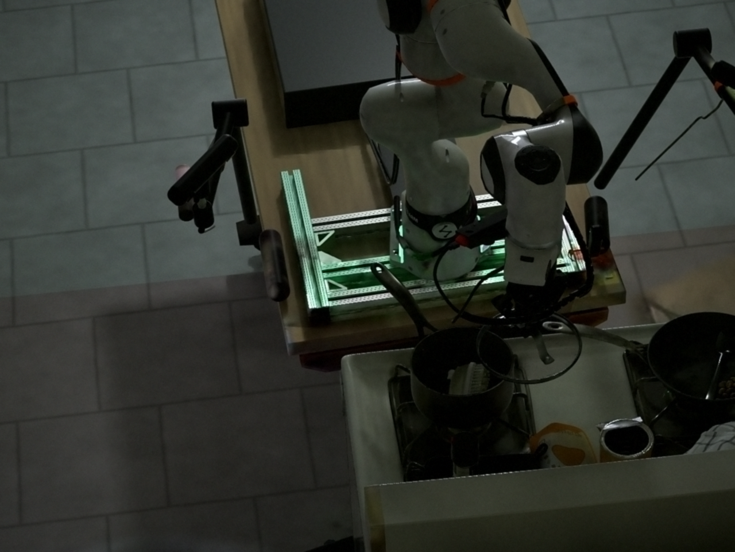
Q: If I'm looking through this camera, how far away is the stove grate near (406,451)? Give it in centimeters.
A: 396
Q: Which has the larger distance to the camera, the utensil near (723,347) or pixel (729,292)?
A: pixel (729,292)
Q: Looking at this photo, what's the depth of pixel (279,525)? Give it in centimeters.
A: 513
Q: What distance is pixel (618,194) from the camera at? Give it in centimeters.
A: 587
